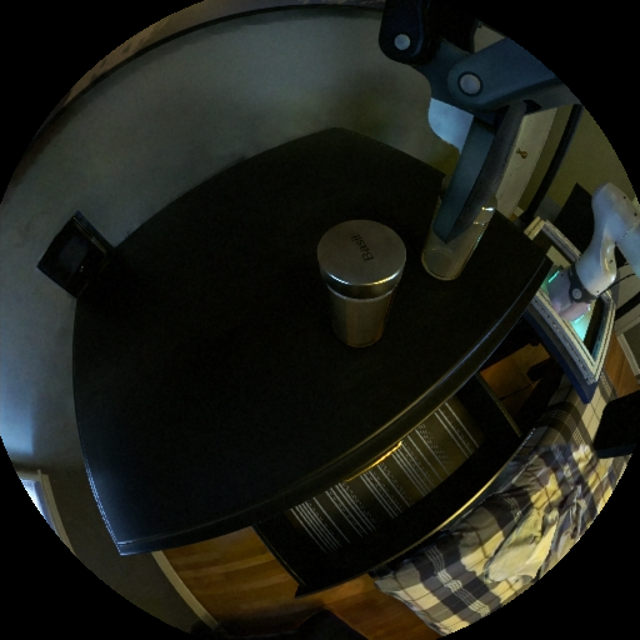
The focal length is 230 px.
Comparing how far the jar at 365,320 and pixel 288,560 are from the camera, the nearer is the jar at 365,320.
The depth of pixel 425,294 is 19.5 centimeters.
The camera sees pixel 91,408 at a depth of 18.4 centimeters.
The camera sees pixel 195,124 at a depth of 25.6 centimeters.
